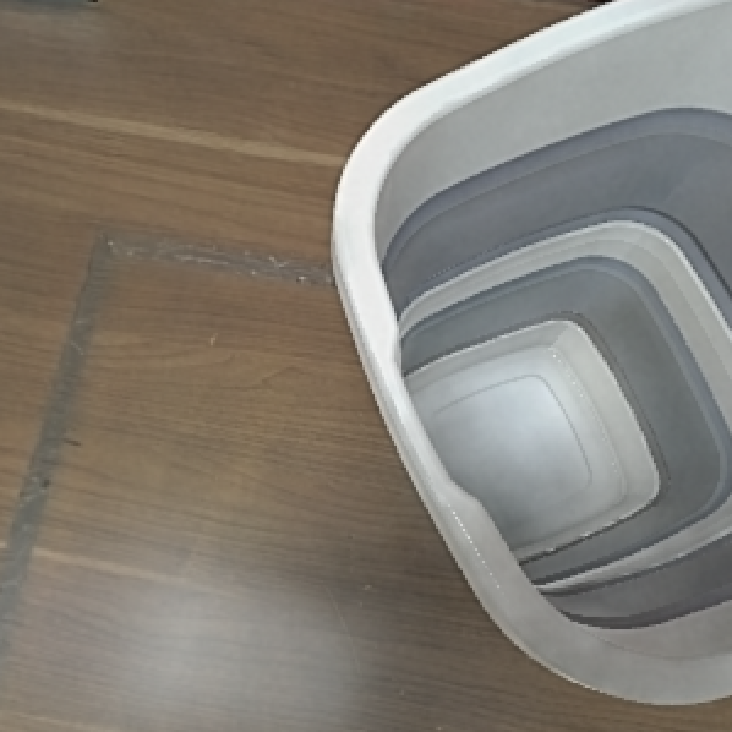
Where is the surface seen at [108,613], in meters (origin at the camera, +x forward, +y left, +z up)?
(0.306, 0.179, -0.174)

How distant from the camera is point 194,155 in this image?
46.5cm

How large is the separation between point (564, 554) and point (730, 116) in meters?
0.220

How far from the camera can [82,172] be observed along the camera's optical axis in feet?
1.477

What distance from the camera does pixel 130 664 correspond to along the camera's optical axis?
0.959 feet

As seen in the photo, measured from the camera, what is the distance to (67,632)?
29.7cm

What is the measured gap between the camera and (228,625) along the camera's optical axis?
310 millimetres

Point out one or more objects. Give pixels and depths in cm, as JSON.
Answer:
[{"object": "open bucket", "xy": [725, 265], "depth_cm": 30.8}]

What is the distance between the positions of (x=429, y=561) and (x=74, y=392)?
0.942ft

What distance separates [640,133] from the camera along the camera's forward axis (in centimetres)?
29.0

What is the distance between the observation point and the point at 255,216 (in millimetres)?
446

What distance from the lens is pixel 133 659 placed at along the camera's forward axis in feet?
0.964

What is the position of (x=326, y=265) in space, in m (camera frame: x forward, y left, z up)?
(0.433, 0.035, 0.060)

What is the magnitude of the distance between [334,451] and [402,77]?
1.033 ft
